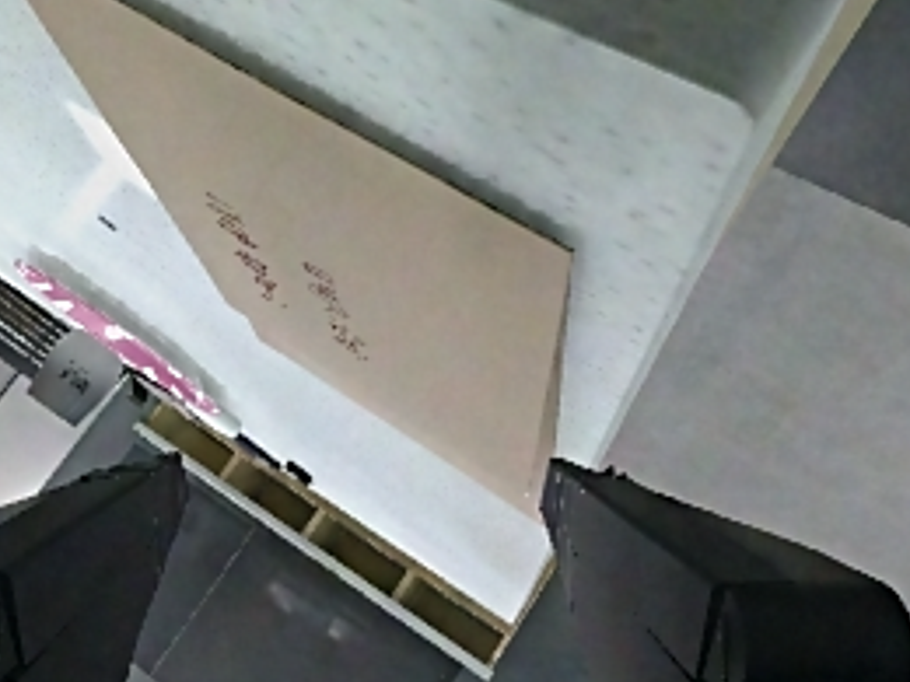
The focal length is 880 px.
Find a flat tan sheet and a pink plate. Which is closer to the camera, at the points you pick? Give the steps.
Flat tan sheet: pixel (442, 274), depth ≈ 22.1 cm
Pink plate: pixel (96, 327), depth ≈ 87.5 cm
Comparison: 22.1 < 87.5
Closer: flat tan sheet
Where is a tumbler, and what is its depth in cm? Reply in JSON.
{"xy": [68, 382], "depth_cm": 103.4}
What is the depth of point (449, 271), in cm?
21.7
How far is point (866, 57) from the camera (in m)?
1.200
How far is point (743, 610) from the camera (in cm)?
9.0
